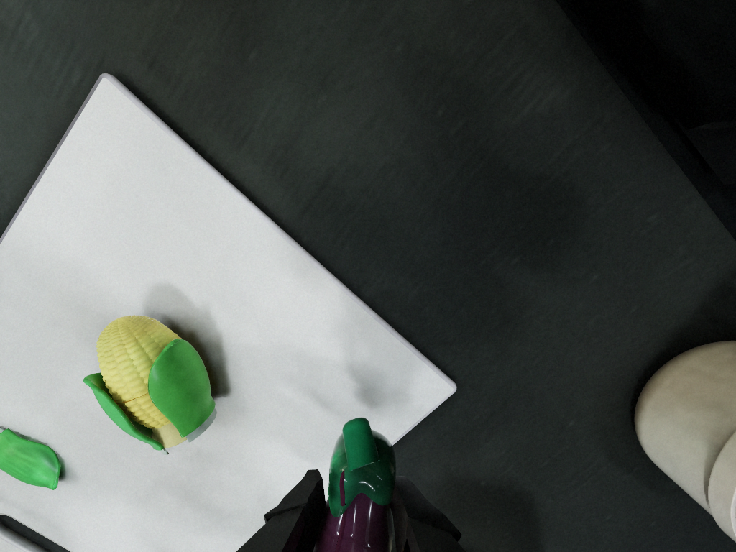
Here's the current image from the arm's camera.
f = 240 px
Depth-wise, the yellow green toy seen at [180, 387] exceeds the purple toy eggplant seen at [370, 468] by 3.8 cm.
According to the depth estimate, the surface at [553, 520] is 19.9 cm from the camera.
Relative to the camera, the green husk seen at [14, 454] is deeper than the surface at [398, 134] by 2.7 cm.
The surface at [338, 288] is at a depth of 15.3 cm.
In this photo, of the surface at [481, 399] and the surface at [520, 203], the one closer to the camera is the surface at [520, 203].
